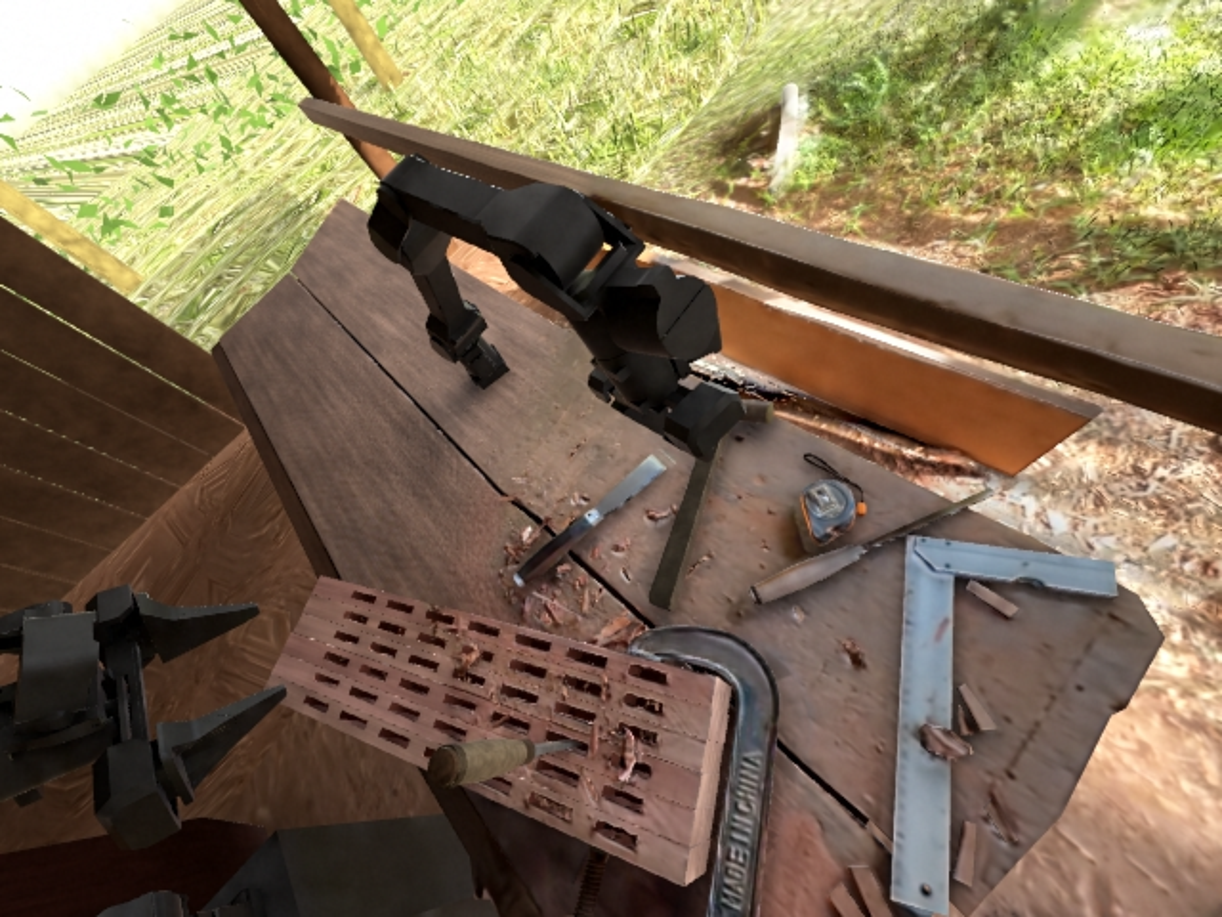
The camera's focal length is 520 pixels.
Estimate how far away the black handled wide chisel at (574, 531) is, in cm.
67.0
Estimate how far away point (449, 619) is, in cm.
64.1
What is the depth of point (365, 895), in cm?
66.0
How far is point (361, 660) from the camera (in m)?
0.62
